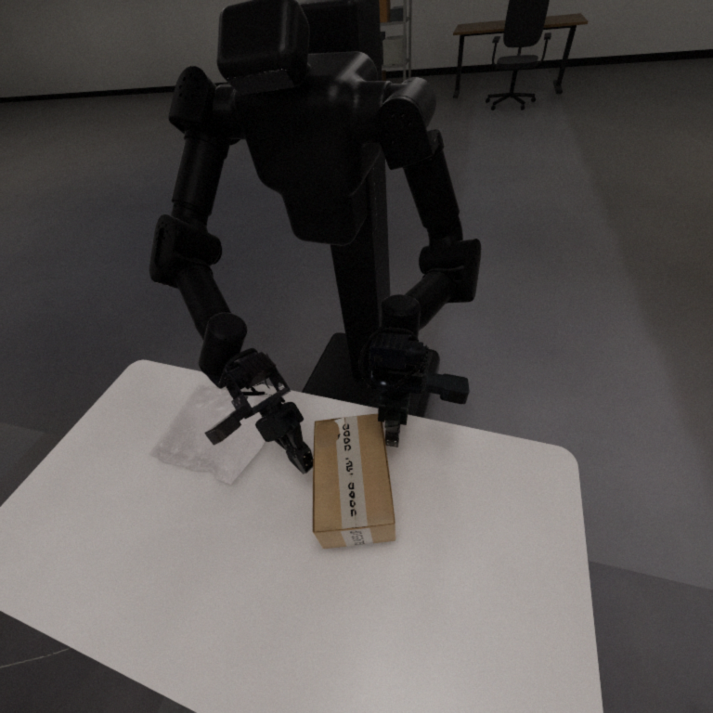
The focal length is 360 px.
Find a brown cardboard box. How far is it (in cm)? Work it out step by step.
Location: (344, 512)
Edge pixels: (342, 417), (356, 545)
Span in pixels = √((356 − 342)² + (545 − 417)²) = 129 px
Physical span ≈ 23.9 cm
Depth = focal length × physical span ÷ span in pixels = 360 × 23.9 ÷ 129 = 66.7 cm
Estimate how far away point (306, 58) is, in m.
0.599
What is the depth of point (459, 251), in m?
0.774
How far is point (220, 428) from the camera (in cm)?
59.8
